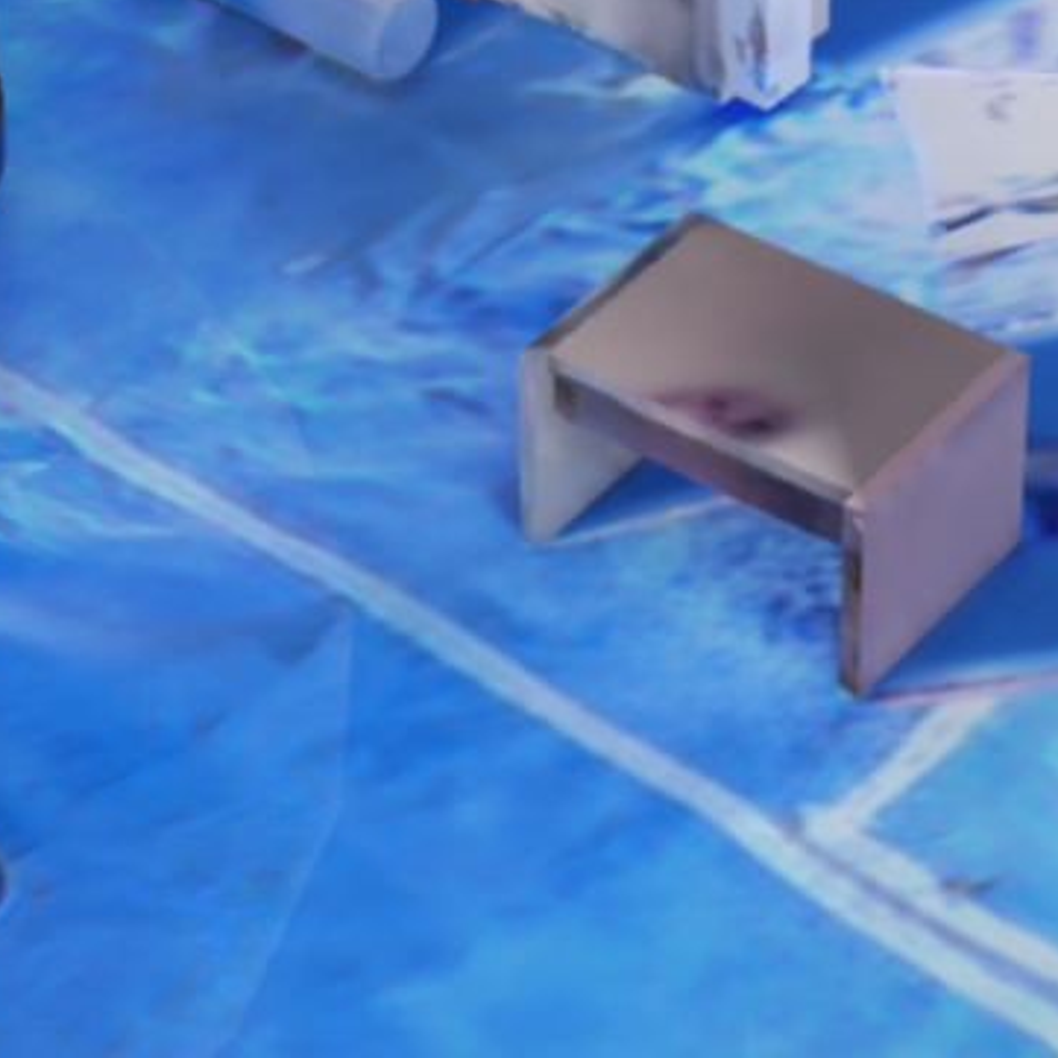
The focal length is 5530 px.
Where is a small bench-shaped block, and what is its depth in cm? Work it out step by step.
Location: (871, 370)
Opposite edges: (539, 336), (1005, 556)
Apparent span = √((1005 − 539)² + (556 − 336)²) = 515 px
Real span ≈ 33.4 cm
Depth = focal length × real span ÷ apparent span = 5530 × 33.4 ÷ 515 = 358.6 cm
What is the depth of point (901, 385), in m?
3.467
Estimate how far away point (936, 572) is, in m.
3.495
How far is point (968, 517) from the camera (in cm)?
350.3
